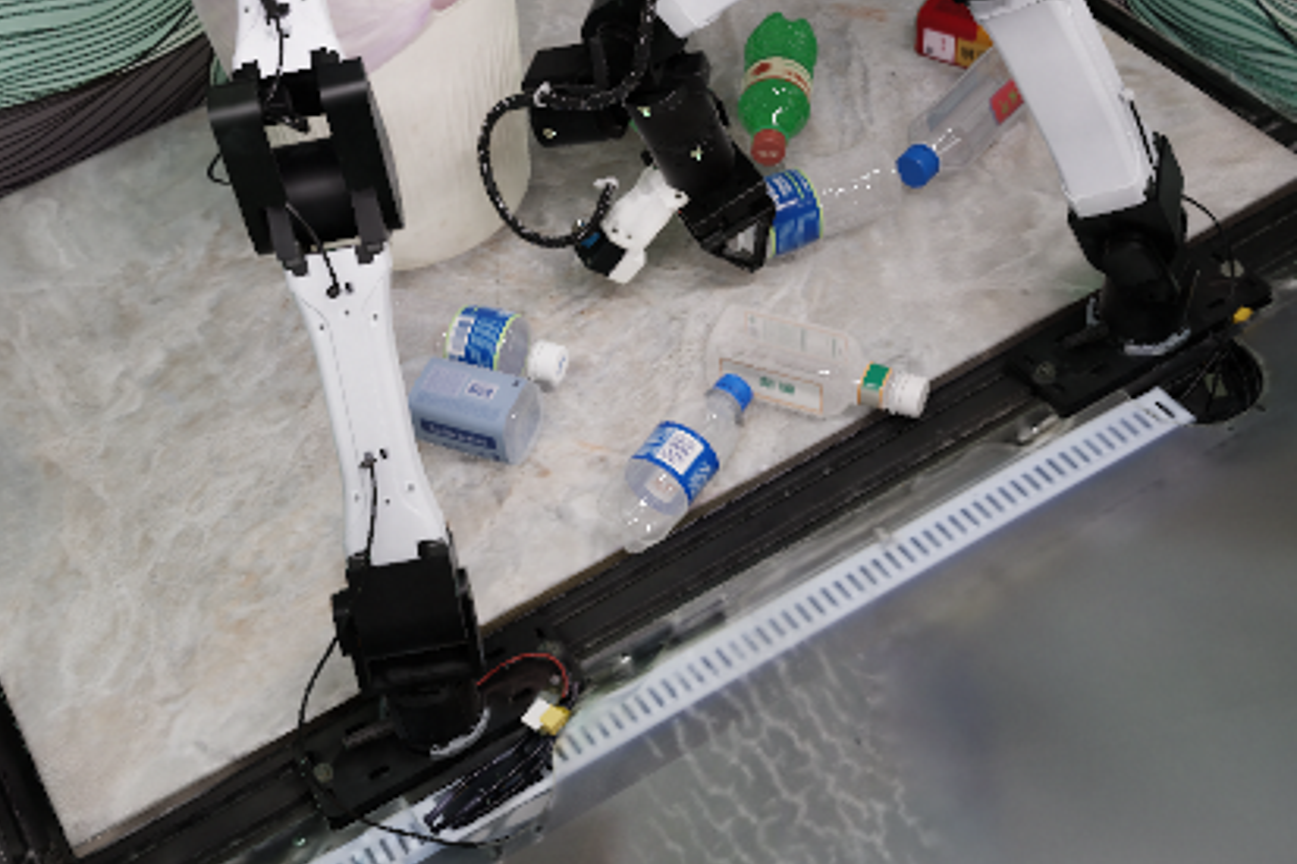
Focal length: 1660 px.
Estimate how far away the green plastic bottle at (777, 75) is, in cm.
143.7
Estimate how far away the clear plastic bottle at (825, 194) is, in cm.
136.0
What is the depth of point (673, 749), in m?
1.10
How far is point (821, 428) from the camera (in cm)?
125.2
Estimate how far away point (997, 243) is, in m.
1.34
